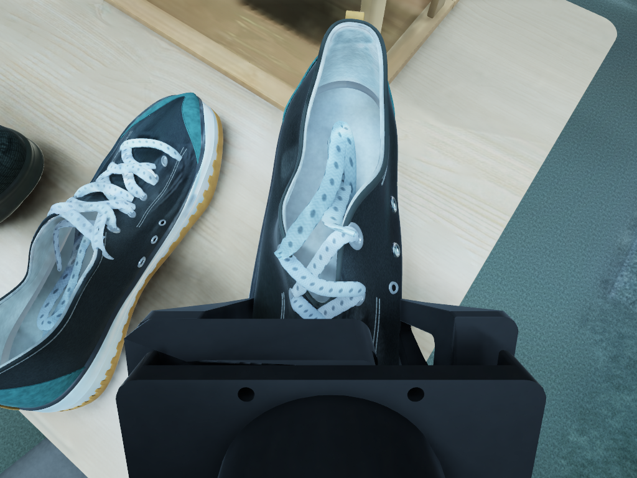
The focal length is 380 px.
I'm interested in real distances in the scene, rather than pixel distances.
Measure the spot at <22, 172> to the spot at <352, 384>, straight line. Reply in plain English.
roughly 0.325 metres

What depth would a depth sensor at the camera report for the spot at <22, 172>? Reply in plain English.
About 0.294 metres from the camera.

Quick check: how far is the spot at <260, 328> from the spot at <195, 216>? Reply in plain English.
0.218 metres or so.

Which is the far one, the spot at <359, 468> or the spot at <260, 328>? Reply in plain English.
It would be the spot at <260, 328>.

